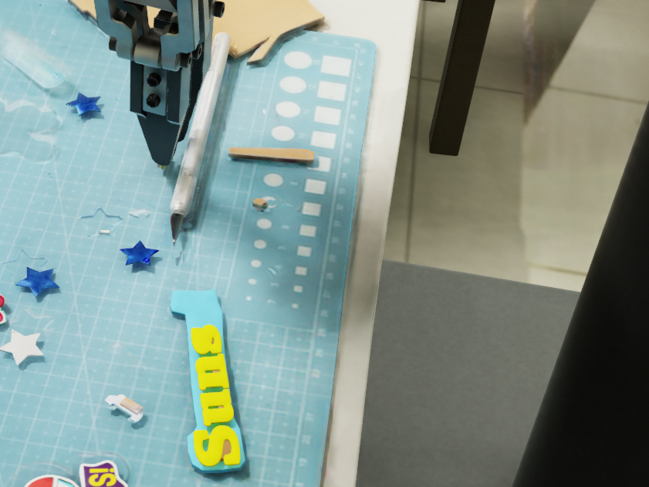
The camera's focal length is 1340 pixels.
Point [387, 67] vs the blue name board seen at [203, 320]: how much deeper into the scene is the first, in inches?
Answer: 5.2
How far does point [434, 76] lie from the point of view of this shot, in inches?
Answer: 73.6
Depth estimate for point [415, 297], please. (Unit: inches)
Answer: 47.4
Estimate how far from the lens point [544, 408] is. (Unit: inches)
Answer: 36.6
